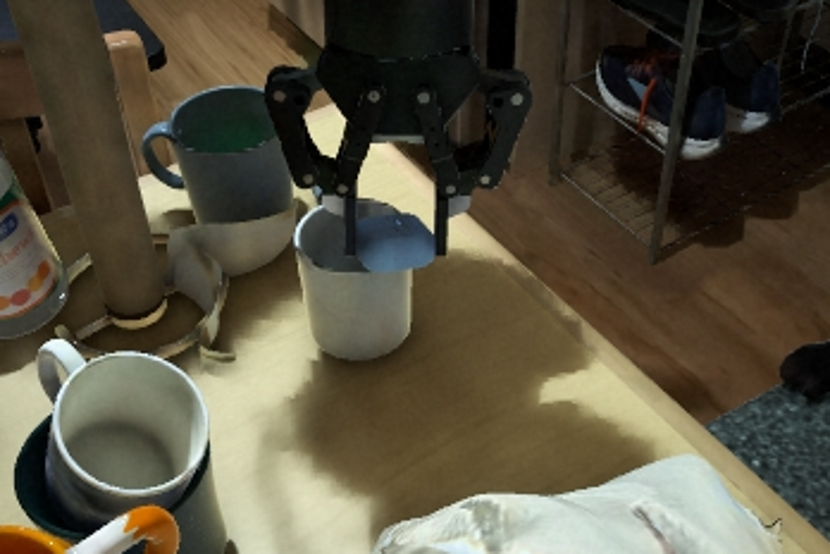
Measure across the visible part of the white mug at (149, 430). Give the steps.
Actual size ≈ 7.8 cm
Edges: (50, 438), (209, 426)
Size in the image = sqrt((209 - 50)^2 + (438 - 426)^2) = 159 px
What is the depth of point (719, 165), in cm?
212.0
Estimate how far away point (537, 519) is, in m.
0.495
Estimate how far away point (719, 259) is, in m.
1.942
